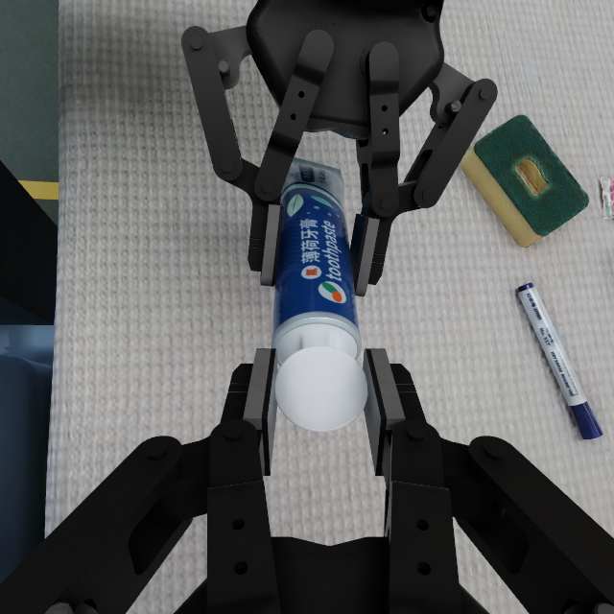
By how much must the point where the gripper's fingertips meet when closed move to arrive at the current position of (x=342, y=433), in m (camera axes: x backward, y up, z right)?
(-0.217, -0.075, 0.023)

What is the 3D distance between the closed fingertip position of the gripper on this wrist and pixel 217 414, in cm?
22.2

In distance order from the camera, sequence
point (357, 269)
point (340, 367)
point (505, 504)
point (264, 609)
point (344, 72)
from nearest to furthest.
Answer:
1. point (264, 609)
2. point (505, 504)
3. point (340, 367)
4. point (344, 72)
5. point (357, 269)

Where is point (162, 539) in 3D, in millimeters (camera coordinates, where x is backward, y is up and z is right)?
(-117, -57, -36)

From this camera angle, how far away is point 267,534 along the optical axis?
0.091 metres

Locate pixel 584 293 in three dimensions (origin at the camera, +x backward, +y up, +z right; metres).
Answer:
(-0.446, 0.013, 0.261)

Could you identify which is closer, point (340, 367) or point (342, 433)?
point (340, 367)

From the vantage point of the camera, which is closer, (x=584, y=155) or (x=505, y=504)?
(x=505, y=504)

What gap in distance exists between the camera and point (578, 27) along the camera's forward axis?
0.521 meters

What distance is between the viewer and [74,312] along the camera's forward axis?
0.357m

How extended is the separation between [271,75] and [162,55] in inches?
11.12

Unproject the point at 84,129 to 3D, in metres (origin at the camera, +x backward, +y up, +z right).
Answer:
(-0.390, 0.146, -0.183)

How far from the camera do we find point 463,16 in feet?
1.627

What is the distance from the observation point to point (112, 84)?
40.4cm

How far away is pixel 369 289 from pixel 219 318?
0.428 ft

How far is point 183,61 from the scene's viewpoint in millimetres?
422

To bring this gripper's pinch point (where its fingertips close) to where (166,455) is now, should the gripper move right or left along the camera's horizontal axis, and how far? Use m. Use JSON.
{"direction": "left", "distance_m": 0.039}

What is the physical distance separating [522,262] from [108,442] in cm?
38.4

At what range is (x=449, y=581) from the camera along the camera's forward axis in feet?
0.272

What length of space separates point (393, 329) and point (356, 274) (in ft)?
0.637

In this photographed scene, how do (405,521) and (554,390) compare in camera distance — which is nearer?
(405,521)

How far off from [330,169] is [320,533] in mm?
265

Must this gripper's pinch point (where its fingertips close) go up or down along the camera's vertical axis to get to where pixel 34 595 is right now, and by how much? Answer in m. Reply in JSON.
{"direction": "down", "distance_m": 0.027}

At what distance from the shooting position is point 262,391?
0.138 metres

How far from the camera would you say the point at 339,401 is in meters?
0.151

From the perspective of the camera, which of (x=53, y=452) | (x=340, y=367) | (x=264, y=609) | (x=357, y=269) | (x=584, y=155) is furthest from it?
(x=584, y=155)

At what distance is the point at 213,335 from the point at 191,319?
0.021 m
